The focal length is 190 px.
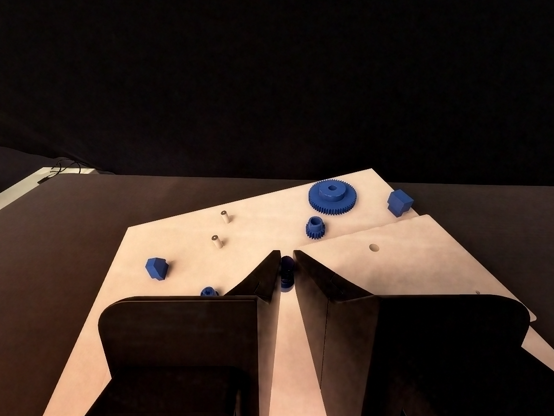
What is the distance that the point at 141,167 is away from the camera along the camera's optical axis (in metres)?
1.03

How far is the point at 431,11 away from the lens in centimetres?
39.4

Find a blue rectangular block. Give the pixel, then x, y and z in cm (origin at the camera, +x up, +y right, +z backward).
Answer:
(399, 197), at (1.2, 13.8, -21.6)

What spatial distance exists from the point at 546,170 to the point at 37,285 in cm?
128.5

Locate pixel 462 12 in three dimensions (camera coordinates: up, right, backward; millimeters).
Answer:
(392, 372, -389)

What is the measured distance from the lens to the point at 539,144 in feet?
1.92

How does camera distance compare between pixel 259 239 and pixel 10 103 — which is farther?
pixel 10 103

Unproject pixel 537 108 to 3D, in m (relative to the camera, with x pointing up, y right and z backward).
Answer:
(0.263, 0.689, -0.515)

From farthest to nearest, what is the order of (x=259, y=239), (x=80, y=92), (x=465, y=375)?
(x=80, y=92) → (x=259, y=239) → (x=465, y=375)

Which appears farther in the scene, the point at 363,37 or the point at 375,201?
the point at 363,37

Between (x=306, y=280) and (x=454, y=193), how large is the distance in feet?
0.93

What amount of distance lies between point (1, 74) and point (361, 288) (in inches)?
52.17

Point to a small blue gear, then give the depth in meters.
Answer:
(312, 229), 0.216 meters

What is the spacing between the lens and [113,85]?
0.66 metres

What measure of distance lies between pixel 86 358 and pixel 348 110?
734 millimetres

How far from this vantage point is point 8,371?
176 millimetres

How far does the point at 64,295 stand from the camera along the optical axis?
22.4cm

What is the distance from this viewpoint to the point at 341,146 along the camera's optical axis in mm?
709

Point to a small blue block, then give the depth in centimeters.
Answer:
(156, 269), 20.2 centimeters

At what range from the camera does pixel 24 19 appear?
52.2 cm
